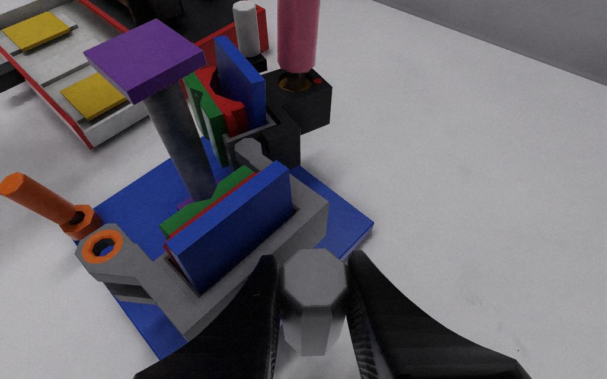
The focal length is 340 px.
Input: Tell the distance of the fingers tips to the long purple-ended rod.
Output: 0.093 m.
Input: From the tips of the fingers, how far forward along the approach axis is the pin?
Output: 0.068 m.
Input: If I want the jaws centered on the pin vertically in the wrist view, how far up or down do I go?
Output: 0.009 m up.
Input: right shift needed to reach the pin? Return a boolean.
Output: False
Input: which way to nudge the arm for the yellow square tile @ (37, 35), left or right
Output: Left.
